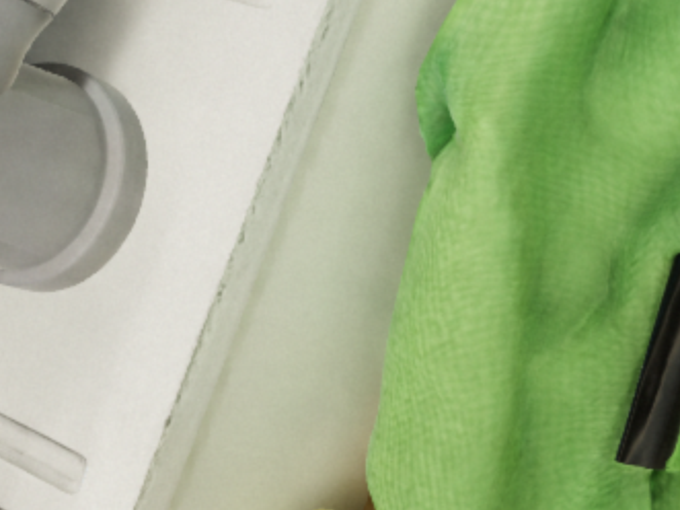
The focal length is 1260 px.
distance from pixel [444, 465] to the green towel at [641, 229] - 7 cm
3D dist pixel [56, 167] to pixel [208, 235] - 3 cm
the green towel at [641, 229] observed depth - 29 cm
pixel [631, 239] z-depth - 29 cm
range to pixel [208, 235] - 27 cm
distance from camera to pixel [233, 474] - 29 cm
